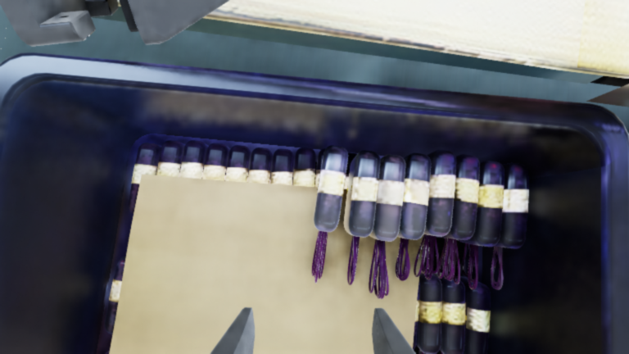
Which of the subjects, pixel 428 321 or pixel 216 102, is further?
pixel 428 321

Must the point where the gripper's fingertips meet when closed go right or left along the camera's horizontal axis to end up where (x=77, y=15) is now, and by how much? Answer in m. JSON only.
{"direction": "left", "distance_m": 0.068}

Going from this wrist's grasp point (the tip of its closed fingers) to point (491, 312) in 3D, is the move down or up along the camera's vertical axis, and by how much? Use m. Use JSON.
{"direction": "down", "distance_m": 0.100}

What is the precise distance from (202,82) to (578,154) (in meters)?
0.303

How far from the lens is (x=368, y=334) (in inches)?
14.20

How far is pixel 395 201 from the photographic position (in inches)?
12.47

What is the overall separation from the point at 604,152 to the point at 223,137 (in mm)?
361

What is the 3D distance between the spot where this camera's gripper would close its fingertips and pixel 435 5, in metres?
0.189

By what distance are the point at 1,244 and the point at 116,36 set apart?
928mm

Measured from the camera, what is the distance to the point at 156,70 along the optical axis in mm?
246

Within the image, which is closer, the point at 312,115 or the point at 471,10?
the point at 471,10

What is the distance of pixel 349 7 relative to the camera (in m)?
0.197

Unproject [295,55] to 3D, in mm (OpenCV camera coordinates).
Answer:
(-57, -362, 972)

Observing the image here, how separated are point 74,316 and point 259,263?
0.194m

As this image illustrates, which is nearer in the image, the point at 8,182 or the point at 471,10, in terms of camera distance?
the point at 471,10

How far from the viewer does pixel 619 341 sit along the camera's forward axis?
22.8 cm

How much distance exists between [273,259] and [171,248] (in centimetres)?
11.5

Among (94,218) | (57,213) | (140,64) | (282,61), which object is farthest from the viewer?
(282,61)

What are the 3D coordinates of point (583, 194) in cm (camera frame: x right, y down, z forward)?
(21.4, 1.4, 26.0)

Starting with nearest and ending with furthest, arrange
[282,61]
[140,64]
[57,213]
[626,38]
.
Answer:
1. [626,38]
2. [140,64]
3. [57,213]
4. [282,61]

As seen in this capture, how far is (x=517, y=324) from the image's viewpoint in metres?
0.324

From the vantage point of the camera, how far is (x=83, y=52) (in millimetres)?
963

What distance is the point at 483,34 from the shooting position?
0.645 feet

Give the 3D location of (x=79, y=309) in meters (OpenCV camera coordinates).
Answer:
(-0.248, 0.139, 0.344)

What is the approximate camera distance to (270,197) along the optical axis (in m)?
0.376

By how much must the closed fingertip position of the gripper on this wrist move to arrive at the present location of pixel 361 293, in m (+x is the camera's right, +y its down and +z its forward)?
(0.053, 0.078, 0.243)

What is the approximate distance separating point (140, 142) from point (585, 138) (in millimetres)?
466
